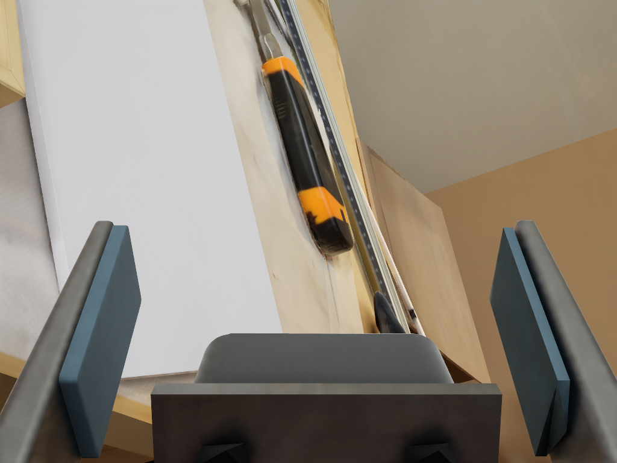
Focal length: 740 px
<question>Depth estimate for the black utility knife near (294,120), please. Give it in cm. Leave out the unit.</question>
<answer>49.0</answer>
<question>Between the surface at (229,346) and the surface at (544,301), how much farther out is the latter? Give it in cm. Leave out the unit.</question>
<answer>6.5</answer>
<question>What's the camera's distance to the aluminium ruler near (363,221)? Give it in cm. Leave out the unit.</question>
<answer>57.3</answer>
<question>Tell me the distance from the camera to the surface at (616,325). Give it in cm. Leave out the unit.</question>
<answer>181.4</answer>
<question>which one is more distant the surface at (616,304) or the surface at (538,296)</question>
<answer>surface at (616,304)</answer>
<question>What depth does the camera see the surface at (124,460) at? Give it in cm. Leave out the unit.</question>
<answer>62.8</answer>
